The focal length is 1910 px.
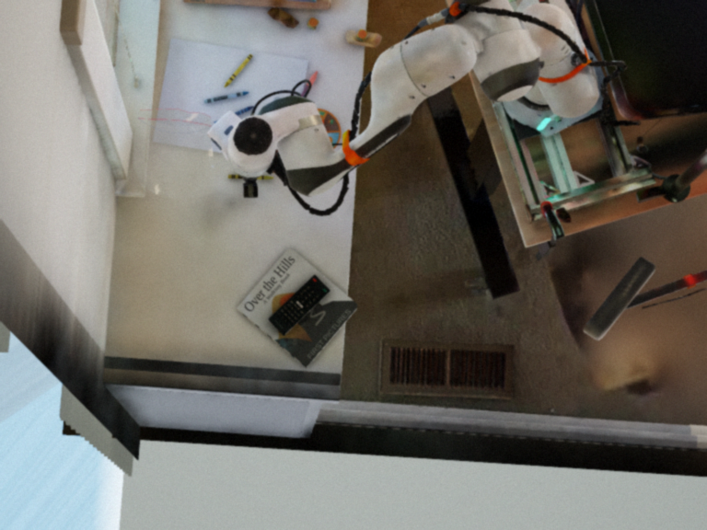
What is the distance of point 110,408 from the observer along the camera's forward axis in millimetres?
3952

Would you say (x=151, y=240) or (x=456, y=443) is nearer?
(x=151, y=240)

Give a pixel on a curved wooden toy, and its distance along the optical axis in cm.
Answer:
[369, 42], 384.3 cm

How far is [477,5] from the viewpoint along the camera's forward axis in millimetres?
3387

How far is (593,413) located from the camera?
15.931 ft

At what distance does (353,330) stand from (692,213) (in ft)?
3.060

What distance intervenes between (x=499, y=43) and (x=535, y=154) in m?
0.737

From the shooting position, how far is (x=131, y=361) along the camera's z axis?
373.8 centimetres

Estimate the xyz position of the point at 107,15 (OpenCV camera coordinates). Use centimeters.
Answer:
(-41.8, -42.5, 325.0)

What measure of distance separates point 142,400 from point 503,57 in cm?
118.4

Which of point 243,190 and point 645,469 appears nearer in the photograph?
point 243,190

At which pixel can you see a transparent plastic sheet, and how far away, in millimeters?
(171,143), 3752 millimeters

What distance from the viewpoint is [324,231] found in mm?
3801

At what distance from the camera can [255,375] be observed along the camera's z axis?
12.283 feet

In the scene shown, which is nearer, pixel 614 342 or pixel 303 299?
pixel 303 299

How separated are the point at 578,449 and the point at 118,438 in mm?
1271

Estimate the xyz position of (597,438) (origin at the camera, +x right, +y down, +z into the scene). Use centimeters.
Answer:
(61.3, 43.5, 479.8)

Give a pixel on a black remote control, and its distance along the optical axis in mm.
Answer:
[283, 314], 3736 mm

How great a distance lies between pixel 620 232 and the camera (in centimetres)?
493.3

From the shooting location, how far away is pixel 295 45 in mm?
3859
